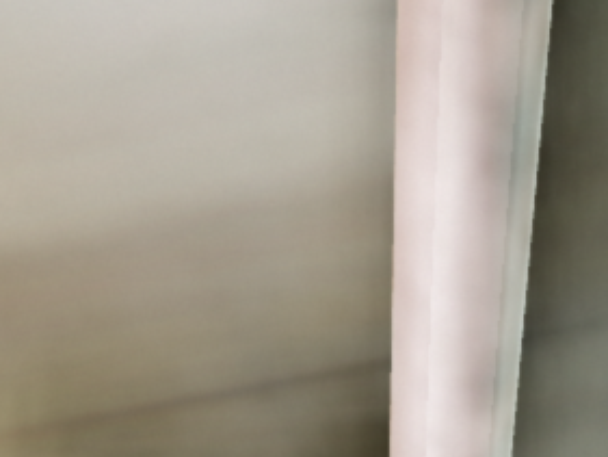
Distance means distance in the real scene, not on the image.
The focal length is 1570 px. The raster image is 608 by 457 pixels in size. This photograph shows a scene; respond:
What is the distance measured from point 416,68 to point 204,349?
0.138 ft

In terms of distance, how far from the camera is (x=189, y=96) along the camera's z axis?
0.329 feet

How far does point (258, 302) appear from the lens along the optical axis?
11.2 cm

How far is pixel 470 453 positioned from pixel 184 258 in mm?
27

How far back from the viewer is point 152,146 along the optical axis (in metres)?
0.103

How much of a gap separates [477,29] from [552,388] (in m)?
0.047

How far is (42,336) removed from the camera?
11.5 centimetres

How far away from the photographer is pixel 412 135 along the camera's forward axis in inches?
3.20

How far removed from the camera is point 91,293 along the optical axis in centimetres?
11.2

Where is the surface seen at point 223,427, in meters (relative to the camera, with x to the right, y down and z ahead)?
(-0.006, 0.015, 0.120)

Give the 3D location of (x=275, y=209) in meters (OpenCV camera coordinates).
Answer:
(-0.002, -0.001, 0.106)

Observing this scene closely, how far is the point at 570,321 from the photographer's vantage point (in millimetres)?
112

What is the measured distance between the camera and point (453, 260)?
0.085m

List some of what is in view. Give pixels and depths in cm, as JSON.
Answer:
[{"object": "pink pencil", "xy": [453, 9], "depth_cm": 7.5}]

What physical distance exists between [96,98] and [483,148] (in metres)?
0.031
